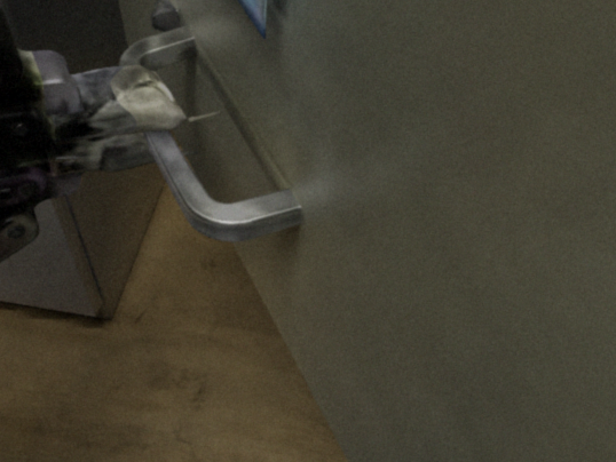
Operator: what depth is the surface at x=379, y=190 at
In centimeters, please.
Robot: 15.0 cm
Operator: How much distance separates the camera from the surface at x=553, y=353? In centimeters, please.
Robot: 11.2 cm
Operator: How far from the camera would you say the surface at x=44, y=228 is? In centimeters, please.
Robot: 63.1 cm
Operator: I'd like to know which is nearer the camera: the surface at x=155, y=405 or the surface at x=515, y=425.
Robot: The surface at x=515, y=425
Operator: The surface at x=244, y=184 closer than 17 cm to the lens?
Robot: No
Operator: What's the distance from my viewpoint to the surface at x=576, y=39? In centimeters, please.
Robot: 8.4 cm
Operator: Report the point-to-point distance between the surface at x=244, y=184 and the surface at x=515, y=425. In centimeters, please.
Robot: 15.0 cm
